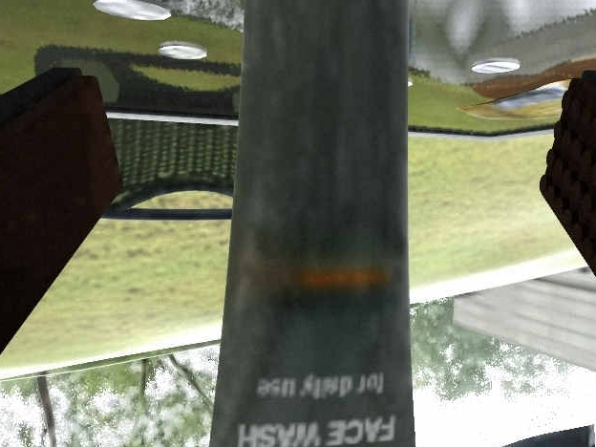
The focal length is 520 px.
Question: Guess how far the grey tube near column 340, row 334 is from the lens. Give it in mm.
Answer: roughly 114 mm

Question: Calculate the distance from the spot at column 49, row 223 to the grey tube near column 340, row 334. Give it in mm.
Answer: roughly 65 mm

Question: How far does the camera sit from the spot at column 49, row 223 (mm)?
Answer: roughly 73 mm

